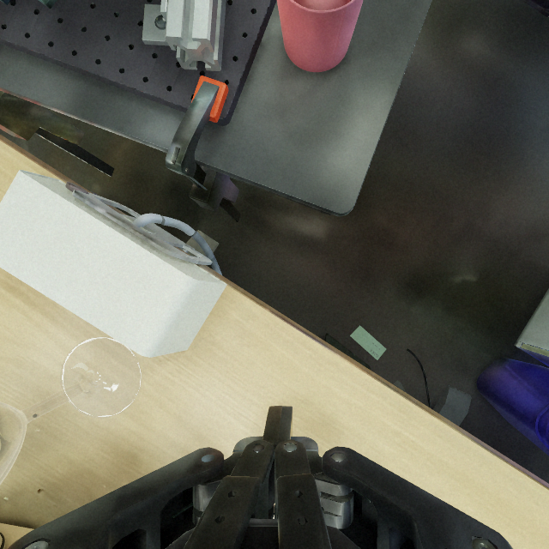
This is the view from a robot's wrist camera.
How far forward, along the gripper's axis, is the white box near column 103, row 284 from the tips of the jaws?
Around 7.1cm to go.

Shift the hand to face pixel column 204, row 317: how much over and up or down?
Just 8.1cm to the left and 4.1cm up.

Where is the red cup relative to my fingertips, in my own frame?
Roughly 2.4cm to the right, 28.4cm up and 9.1cm forward.

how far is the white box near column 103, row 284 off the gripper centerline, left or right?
For the white box near column 103, row 284: 14.5cm to the left.

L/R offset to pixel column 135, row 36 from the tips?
It's 15.4cm to the left.

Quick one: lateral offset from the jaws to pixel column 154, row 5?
Close to 13.1cm to the left.

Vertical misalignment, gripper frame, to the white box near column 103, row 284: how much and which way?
Roughly 7.4cm up.

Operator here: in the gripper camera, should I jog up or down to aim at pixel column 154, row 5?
Head up to aim at pixel column 154, row 5.

